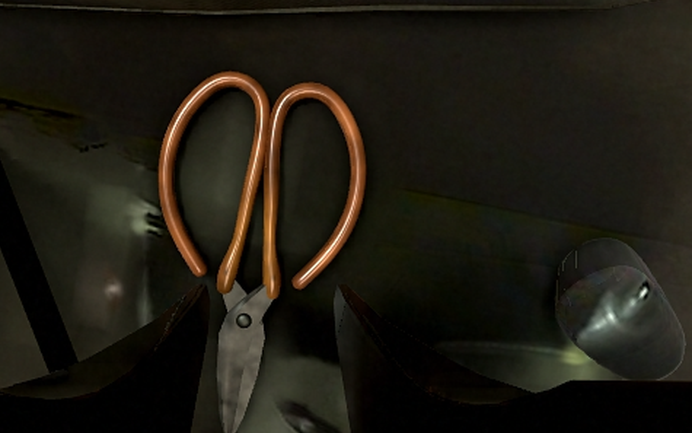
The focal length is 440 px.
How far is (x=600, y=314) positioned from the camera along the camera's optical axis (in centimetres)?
21.9

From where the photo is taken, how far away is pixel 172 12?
200 millimetres

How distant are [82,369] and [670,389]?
82mm

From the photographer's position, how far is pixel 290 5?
20.7 cm

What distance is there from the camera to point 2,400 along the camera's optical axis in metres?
0.039

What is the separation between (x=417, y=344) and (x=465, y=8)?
0.188m

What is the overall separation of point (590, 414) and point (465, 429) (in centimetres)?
2.4

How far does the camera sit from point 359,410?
4.56 inches

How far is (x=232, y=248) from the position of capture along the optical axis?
218 millimetres

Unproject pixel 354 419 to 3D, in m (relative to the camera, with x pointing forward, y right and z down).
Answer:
(0.122, 0.001, 0.055)

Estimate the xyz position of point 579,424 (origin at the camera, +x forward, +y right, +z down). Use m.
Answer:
(0.038, 0.017, 0.016)

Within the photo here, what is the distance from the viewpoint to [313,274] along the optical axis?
0.227 m

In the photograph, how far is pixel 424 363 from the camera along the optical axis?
0.287 feet
